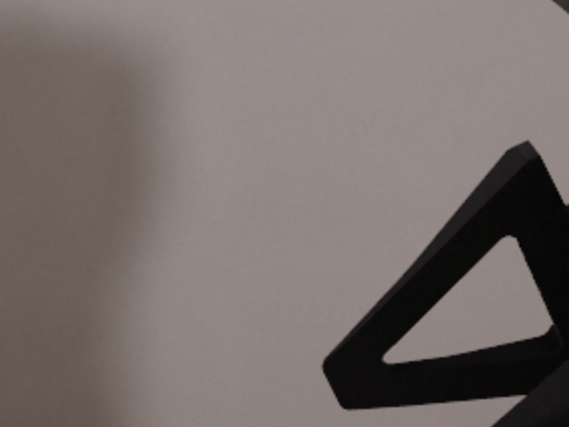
[request] i need the depth for point x=550, y=38
[reply] It's 1.29 m away.
[request] the depth at point x=344, y=238?
[reply] About 1.31 m from the camera.
[request] Depth estimate for point x=40, y=110, please.
[reply] It's roughly 1.24 m from the lens.
[request] How far is point x=82, y=116 from where the picture was taken?
[reply] The camera is 1.24 m from point x=82, y=116.
[request] Along the viewing direction, how far away is point x=384, y=186?
[reply] It's about 1.30 m away.
[request] What's the length of the vector from point x=384, y=186 to point x=82, y=116?
[reply] I get 0.26 m.
